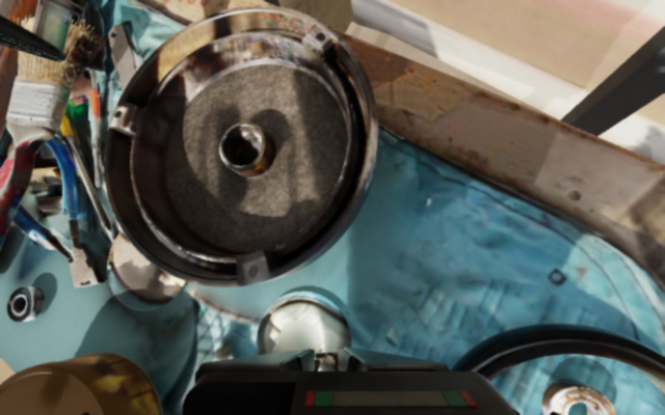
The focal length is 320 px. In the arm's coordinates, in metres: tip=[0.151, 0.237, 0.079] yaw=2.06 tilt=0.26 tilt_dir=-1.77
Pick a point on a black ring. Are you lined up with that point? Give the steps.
Black ring: pixel (496, 359)
Going straight down, the gripper lands at: (349, 335)
Gap right in the picture ≈ 0.086 m
Gap up in the picture ≈ -0.006 m
Picture right, in the arm's axes = (cos(yaw), sin(yaw)) = (cos(2.06), sin(2.06)) = (-0.470, 0.883)
Picture up, in the arm's axes = (-sin(yaw), cos(yaw)) = (-0.883, -0.470)
Move = gap right × picture right + gap up × picture up = 0.086 × (-0.470, 0.883) + (-0.006) × (-0.883, -0.470) = (-0.035, 0.079) m
New position = tip + move = (0.151, 0.237) + (-0.035, 0.079) = (0.116, 0.316) m
Length of the move = √((-0.035)² + 0.079²) = 0.086 m
Lined up (within 0.02 m)? 0.086 ≥ 0.02, so no
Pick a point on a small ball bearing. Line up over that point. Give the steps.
Small ball bearing: pixel (18, 309)
Going straight down, the gripper lands at: (349, 335)
Gap right in the picture ≈ -0.276 m
Gap up in the picture ≈ 0.011 m
Picture right, in the arm's axes = (cos(yaw), sin(yaw)) = (cos(2.06), sin(2.06)) = (-0.470, 0.883)
Picture up, in the arm's axes = (-sin(yaw), cos(yaw)) = (-0.883, -0.470)
Move = gap right × picture right + gap up × picture up = -0.276 × (-0.470, 0.883) + 0.011 × (-0.883, -0.470) = (0.120, -0.249) m
New position = tip + move = (0.151, 0.237) + (0.120, -0.249) = (0.271, -0.012) m
Length of the move = √(0.120² + (-0.249)²) = 0.276 m
Already lined up (within 0.02 m)? 0.276 ≥ 0.02, so no
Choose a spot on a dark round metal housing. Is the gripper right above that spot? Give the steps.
Dark round metal housing: pixel (263, 117)
Going straight down, the gripper lands at: (349, 335)
Gap right in the picture ≈ -0.061 m
Gap up in the picture ≈ 0.156 m
Picture right, in the arm's axes = (cos(yaw), sin(yaw)) = (cos(2.06), sin(2.06)) = (-0.470, 0.883)
Picture up, in the arm's axes = (-sin(yaw), cos(yaw)) = (-0.883, -0.470)
Move = gap right × picture right + gap up × picture up = -0.061 × (-0.470, 0.883) + 0.156 × (-0.883, -0.470) = (-0.109, -0.127) m
New position = tip + move = (0.151, 0.237) + (-0.109, -0.127) = (0.042, 0.110) m
Length of the move = √((-0.109)² + (-0.127)²) = 0.167 m
Lined up (within 0.02 m)? 0.167 ≥ 0.02, so no
